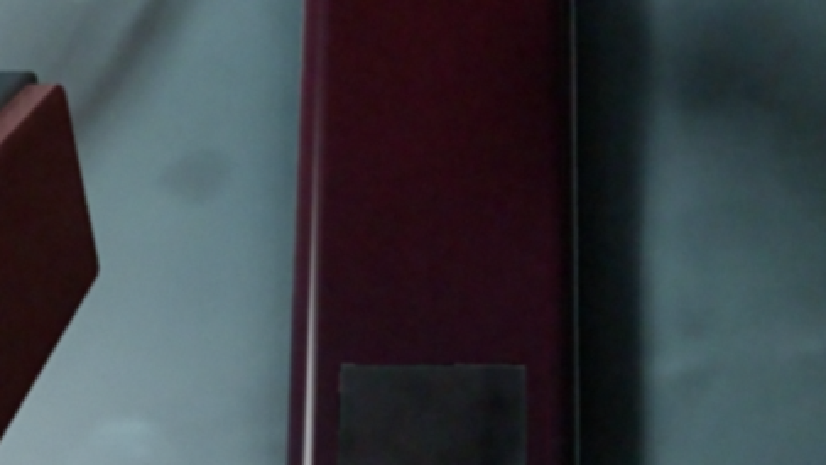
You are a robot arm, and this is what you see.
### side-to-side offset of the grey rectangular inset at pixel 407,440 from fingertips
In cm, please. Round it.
1 cm to the left

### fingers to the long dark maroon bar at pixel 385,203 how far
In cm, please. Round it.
6 cm

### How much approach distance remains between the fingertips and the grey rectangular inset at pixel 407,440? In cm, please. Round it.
3 cm

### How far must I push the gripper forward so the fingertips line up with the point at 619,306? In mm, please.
56 mm

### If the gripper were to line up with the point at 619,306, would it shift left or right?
right

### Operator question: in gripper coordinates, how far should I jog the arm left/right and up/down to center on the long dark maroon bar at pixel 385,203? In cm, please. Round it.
1 cm to the left, 3 cm down

